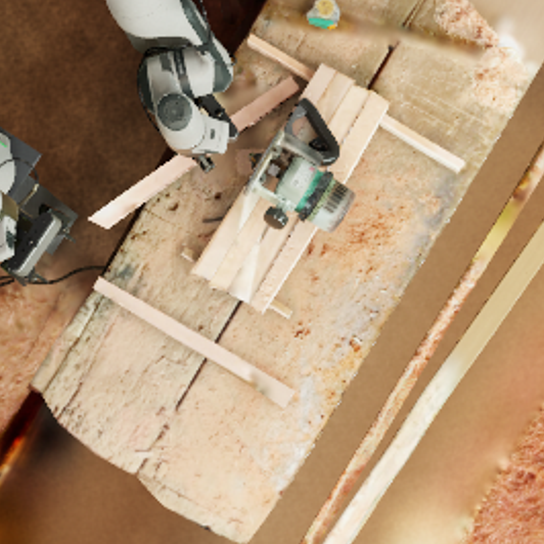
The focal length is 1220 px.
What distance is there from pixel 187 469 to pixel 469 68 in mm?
1090

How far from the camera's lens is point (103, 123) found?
11.616 ft

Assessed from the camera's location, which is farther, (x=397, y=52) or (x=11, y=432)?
(x=11, y=432)

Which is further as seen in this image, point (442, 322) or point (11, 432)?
point (11, 432)

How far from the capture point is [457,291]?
2.829 metres

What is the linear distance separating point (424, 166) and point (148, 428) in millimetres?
845

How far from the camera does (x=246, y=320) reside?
8.946 feet

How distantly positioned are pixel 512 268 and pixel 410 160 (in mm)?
351

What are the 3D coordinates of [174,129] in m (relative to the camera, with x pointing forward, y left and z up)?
(2.433, 0.186, 0.271)

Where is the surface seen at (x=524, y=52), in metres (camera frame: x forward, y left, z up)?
(2.769, -0.565, 0.487)

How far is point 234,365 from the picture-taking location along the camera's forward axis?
8.853ft

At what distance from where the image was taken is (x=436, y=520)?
323.5 cm

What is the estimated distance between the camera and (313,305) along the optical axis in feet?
8.930

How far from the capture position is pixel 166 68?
8.090 feet

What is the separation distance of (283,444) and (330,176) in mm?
593

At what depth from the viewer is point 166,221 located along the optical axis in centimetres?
277.1
